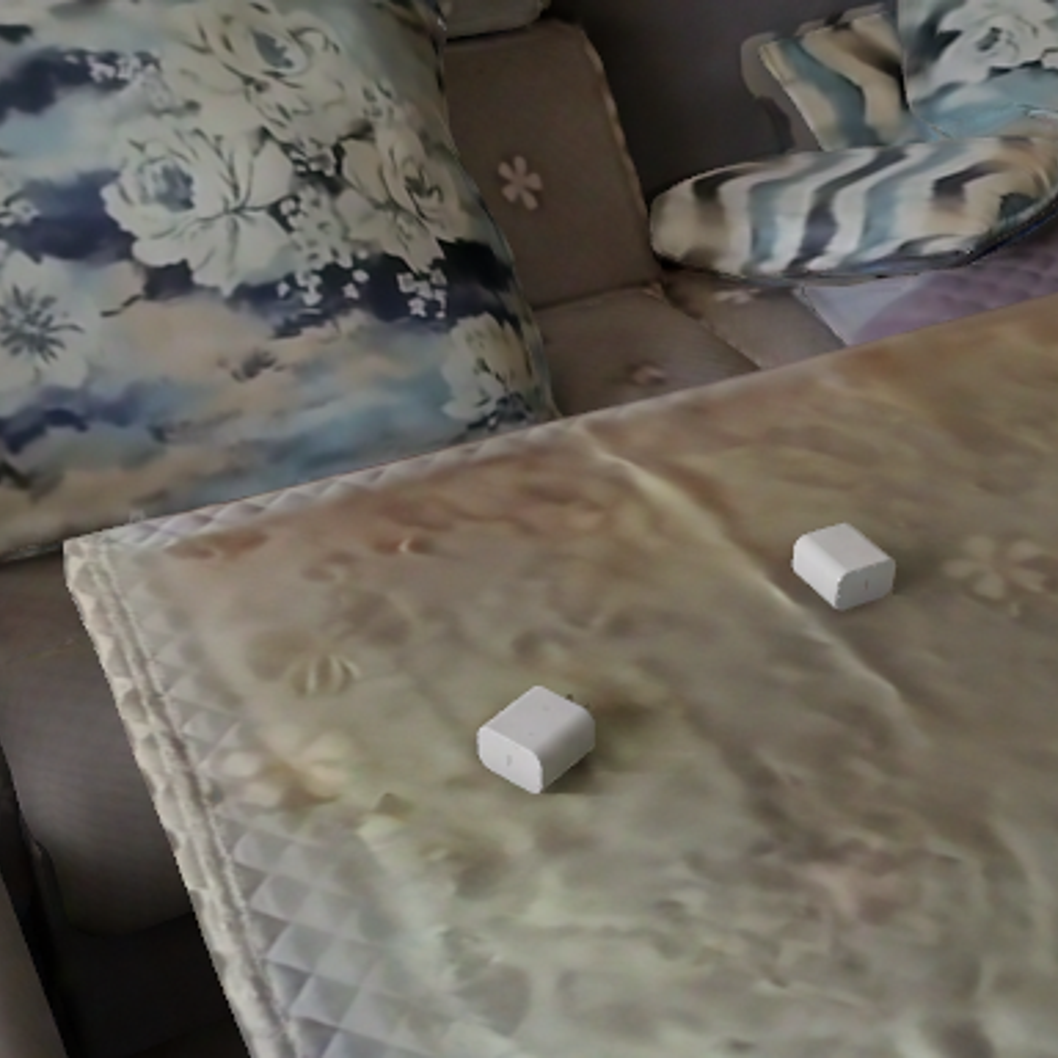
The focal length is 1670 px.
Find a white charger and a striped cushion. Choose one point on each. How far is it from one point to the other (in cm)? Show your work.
White charger: pixel (863, 577), depth ≈ 95.1 cm
Striped cushion: pixel (866, 235), depth ≈ 190.8 cm
Difference in the image plane ≈ 40.2 cm
Depth difference = 190.8 - 95.1 = 95.7 cm
Straight-line distance = √(difference in the image plane² + depth difference²) = √(40.2² + 95.7²) = 103.8 cm
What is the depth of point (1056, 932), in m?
0.758
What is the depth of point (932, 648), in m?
0.930
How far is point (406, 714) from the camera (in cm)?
88.2
